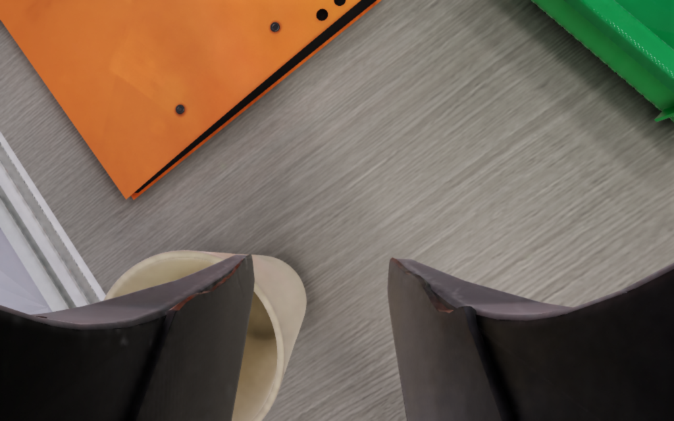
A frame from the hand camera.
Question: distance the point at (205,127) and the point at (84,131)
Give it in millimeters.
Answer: approximately 95 millimeters

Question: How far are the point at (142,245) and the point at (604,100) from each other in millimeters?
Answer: approximately 338 millimeters

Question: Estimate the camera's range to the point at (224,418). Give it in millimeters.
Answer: approximately 93 millimeters

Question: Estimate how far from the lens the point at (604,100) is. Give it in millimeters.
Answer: approximately 301 millimeters

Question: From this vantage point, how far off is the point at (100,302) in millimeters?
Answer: approximately 63 millimeters

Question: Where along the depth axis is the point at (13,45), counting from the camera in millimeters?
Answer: approximately 352 millimeters

